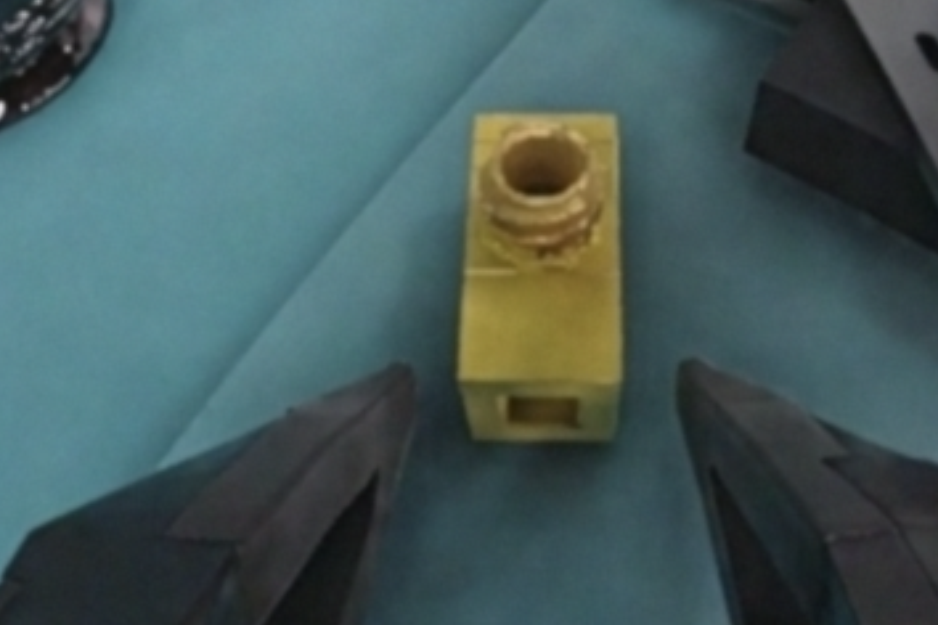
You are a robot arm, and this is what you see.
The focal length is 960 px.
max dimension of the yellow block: 6 cm
